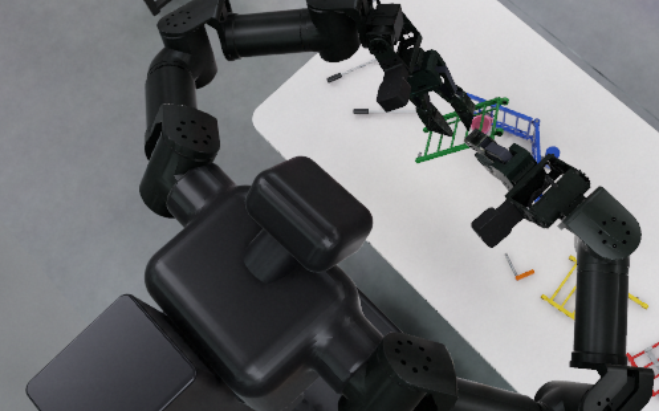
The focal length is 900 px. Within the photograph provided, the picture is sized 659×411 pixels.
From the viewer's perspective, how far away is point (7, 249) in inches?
114.48

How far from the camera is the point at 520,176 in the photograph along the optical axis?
1430 mm

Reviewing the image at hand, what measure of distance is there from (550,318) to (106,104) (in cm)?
178.3

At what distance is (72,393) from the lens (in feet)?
3.658

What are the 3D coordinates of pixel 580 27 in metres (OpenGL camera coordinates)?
(0.796, 0.567, -2.876)

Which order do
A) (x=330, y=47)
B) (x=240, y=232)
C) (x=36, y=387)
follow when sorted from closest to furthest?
(x=36, y=387) < (x=240, y=232) < (x=330, y=47)

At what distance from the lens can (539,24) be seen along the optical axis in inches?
114.04

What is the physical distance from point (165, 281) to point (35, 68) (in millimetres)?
2127

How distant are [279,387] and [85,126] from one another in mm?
2022

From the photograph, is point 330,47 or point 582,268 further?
point 330,47

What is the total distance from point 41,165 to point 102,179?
0.227 metres

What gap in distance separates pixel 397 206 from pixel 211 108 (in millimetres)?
1194

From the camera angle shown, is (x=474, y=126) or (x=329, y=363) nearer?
(x=329, y=363)

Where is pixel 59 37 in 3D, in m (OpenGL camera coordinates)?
(-0.945, 0.586, -3.129)

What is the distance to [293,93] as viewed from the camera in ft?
6.768

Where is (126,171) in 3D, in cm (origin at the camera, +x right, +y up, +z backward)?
(-66.3, 11.1, -293.6)

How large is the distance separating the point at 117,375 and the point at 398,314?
5.353ft

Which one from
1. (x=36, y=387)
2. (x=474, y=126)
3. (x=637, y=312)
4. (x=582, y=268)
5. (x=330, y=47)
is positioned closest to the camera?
(x=36, y=387)

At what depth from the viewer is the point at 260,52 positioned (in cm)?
155.5

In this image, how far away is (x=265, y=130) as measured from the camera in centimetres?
204.5

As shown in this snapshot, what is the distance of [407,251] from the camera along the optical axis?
1.914 m

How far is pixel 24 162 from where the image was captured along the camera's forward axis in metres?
2.997

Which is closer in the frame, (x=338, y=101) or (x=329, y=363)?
(x=329, y=363)
